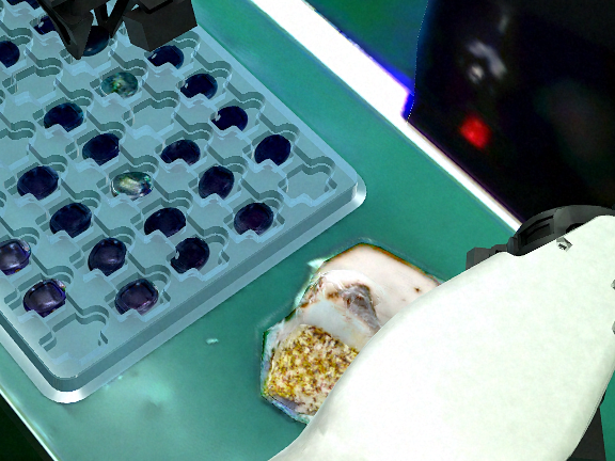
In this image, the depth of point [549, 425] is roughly 0.428 m.
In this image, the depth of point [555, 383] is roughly 0.439 m.
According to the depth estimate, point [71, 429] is 0.690 m from the camera.
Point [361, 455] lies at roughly 0.414 m from the camera.
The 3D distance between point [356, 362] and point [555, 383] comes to 0.082 m.
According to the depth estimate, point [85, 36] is 0.802 m from the camera.
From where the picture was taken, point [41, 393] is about 0.702 m away.
